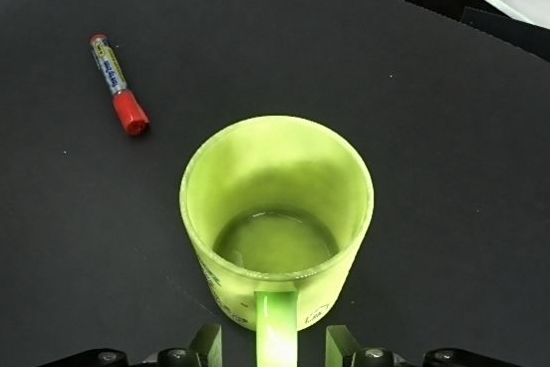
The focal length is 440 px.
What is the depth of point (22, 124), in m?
0.34
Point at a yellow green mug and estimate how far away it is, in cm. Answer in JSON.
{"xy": [273, 188], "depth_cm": 26.5}
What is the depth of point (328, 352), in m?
0.14
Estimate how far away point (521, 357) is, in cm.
22.6
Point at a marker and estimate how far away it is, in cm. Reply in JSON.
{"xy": [103, 49], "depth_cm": 37.1}
